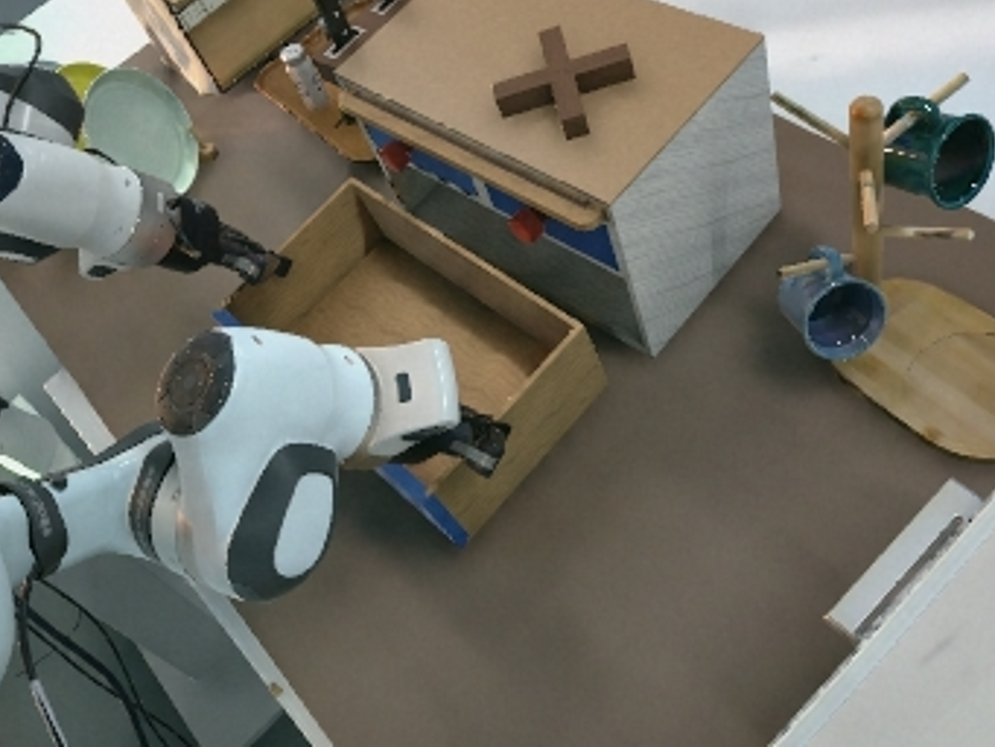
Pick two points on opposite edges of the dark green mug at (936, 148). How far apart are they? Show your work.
Actual size ≈ 6.7 cm
Endpoints: (922, 198), (947, 114)
Apparent size = sqrt((947 - 922)^2 + (198 - 114)^2) = 88 px
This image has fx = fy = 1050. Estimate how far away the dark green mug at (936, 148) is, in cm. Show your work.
Distance from the camera = focal length * actual size / apparent size = 1050 * 6.7 / 88 = 79.9 cm
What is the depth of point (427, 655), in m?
0.95
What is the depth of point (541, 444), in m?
1.00
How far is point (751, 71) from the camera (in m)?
0.96
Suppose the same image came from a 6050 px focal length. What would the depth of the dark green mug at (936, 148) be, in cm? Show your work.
Distance from the camera = focal length * actual size / apparent size = 6050 * 6.7 / 88 = 460.6 cm
